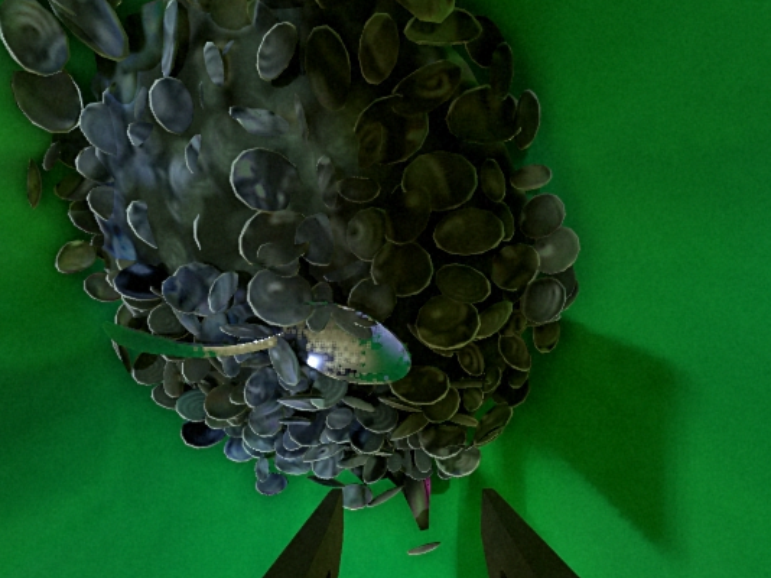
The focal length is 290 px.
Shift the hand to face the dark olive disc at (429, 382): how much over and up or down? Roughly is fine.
right: 1 centimeter, then up: 1 centimeter

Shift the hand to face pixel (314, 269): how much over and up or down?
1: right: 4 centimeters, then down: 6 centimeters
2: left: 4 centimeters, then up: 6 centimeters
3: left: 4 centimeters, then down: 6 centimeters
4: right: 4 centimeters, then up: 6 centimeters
2: left: 4 centimeters, then up: 6 centimeters

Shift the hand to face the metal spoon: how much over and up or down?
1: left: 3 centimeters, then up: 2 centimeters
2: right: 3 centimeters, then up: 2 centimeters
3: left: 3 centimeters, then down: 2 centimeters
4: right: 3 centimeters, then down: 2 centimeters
1: left: 3 centimeters, then up: 2 centimeters

